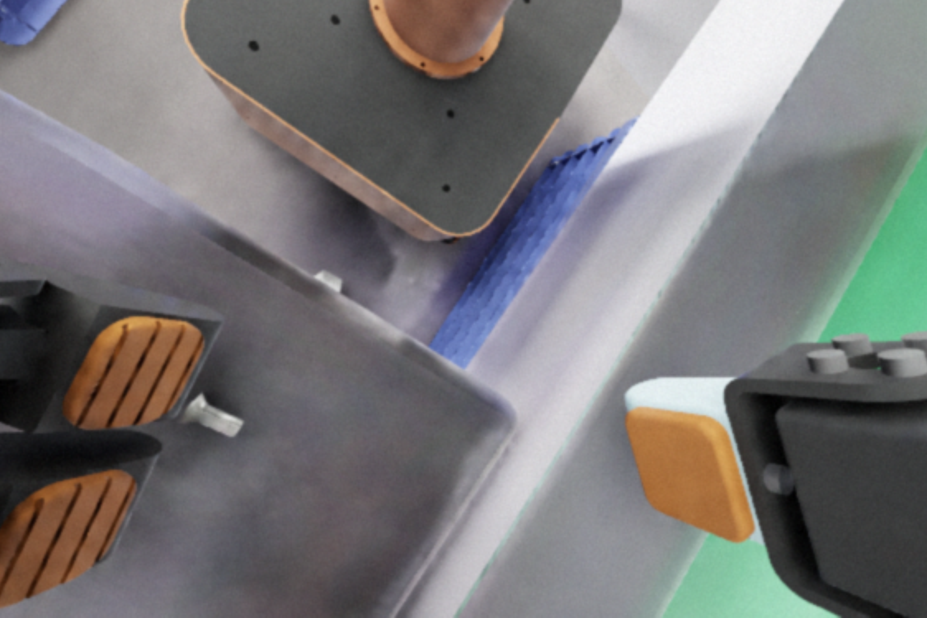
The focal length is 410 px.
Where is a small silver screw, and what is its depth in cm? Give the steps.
Pixel: (202, 412)
Edges: (188, 406), (233, 435)
Size in the image = sqrt((233 - 188)**2 + (435 - 406)**2) = 54 px
Physical size ~ 1.2 cm
Distance from the camera = focal length * physical size / size in the image = 410 * 1.2 / 54 = 9.1 cm
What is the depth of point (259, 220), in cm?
77.5
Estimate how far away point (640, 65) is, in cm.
101.6
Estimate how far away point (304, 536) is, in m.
0.105
